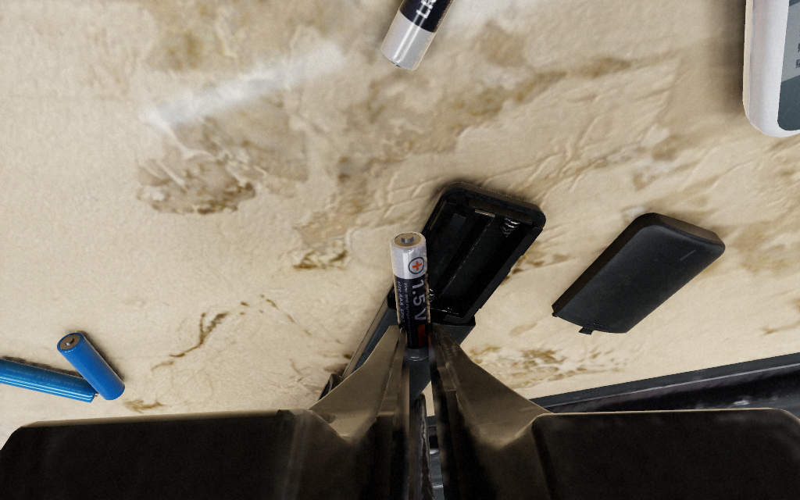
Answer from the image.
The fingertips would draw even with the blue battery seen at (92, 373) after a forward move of two centimetres.
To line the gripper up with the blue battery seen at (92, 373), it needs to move fourteen centimetres to the left.
